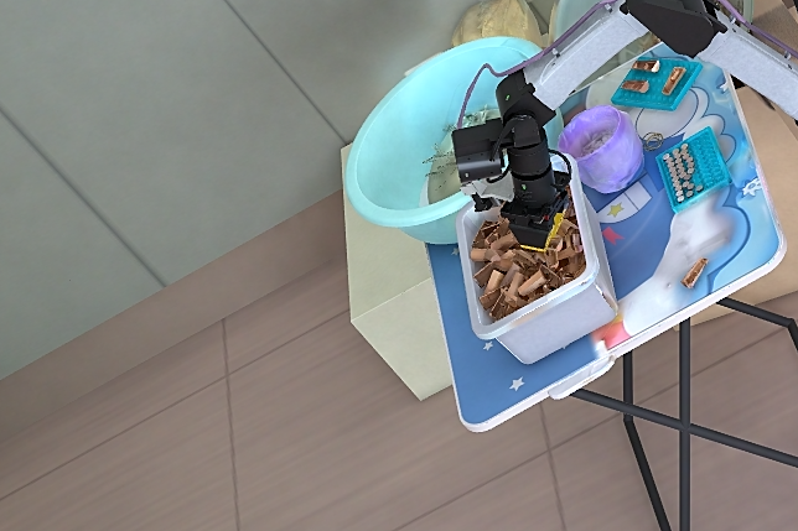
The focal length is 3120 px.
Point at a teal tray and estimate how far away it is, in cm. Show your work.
Pixel: (699, 146)
Opposite edges: (665, 185), (722, 153)
Apparent size = √((722 − 665)² + (185 − 153)²) = 65 px
Real size ≈ 9.7 cm
Depth = focal length × real size ÷ apparent size = 3120 × 9.7 ÷ 65 = 465.6 cm
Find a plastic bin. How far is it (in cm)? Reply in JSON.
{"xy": [578, 306], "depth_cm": 437.6}
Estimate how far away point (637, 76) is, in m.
4.759
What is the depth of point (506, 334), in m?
4.388
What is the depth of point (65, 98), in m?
5.499
